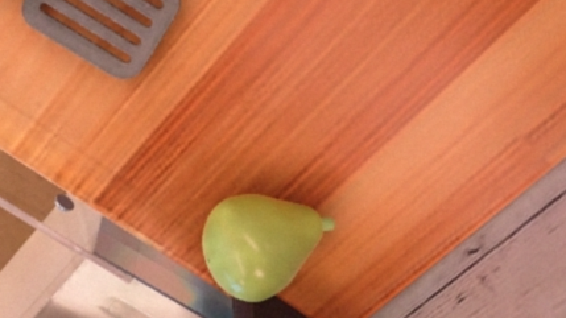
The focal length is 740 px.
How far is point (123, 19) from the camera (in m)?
0.210
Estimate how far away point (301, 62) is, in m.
0.223
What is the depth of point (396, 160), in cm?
24.1
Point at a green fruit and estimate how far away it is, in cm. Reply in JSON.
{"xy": [264, 259], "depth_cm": 22.1}
